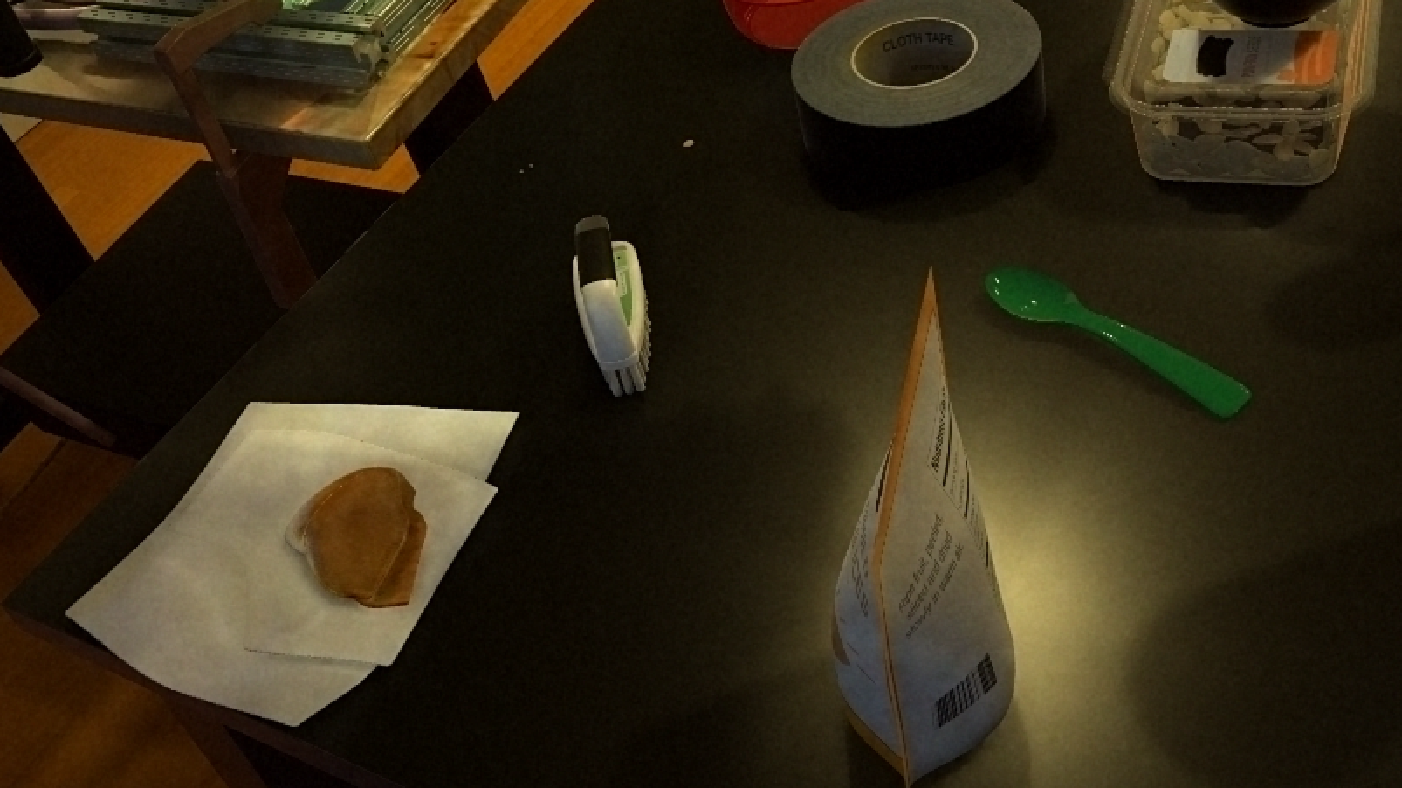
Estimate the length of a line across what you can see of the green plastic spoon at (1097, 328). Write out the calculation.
True span ≈ 15.6 cm
Edge pixels: (988, 274), (1247, 403)
Span in the image = √((1247 - 988)² + (403 - 274)²) = 289 px
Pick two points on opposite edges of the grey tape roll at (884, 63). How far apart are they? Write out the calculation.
True span ≈ 14.8 cm
Edge pixels: (798, 113), (1042, 65)
Span in the image = √((1042 - 798)² + (113 - 65)²) = 249 px
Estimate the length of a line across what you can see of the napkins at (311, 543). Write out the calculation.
True span ≈ 20.2 cm
Edge pixels: (180, 692), (430, 409)
Span in the image = √((430 - 180)² + (692 - 409)²) = 378 px
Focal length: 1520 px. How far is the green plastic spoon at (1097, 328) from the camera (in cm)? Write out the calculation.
Depth = focal length · true span / span in the image = 1520 · 15.6 / 289 = 82.0 cm
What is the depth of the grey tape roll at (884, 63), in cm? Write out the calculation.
Depth = focal length · true span / span in the image = 1520 · 14.8 / 249 = 90.3 cm
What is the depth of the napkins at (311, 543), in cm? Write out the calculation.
Depth = focal length · true span / span in the image = 1520 · 20.2 / 378 = 81.2 cm
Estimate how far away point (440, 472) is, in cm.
81.5
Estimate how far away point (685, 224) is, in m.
0.946
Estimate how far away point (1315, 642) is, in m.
0.637
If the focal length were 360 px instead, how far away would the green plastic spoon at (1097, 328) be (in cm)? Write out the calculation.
Depth = focal length · true span / span in the image = 360 · 15.6 / 289 = 19.4 cm
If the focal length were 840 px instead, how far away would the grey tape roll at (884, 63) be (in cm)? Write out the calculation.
Depth = focal length · true span / span in the image = 840 · 14.8 / 249 = 49.9 cm
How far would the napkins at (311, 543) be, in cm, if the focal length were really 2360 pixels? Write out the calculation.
Depth = focal length · true span / span in the image = 2360 · 20.2 / 378 = 126.1 cm
